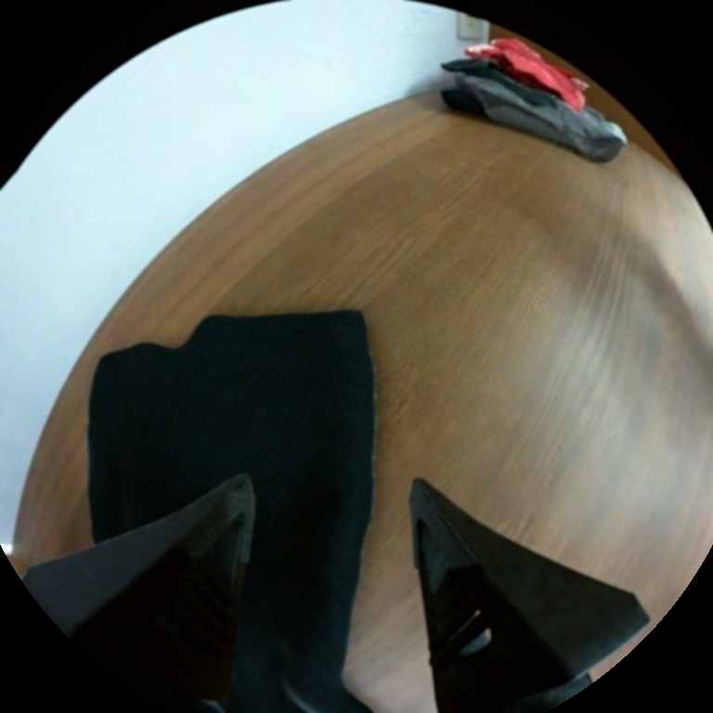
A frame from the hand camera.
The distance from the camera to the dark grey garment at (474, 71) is 24.2 centimeters.
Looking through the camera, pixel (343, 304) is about 18.5 centimeters away.
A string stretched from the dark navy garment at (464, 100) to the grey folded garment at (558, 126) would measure 14.9 centimeters.
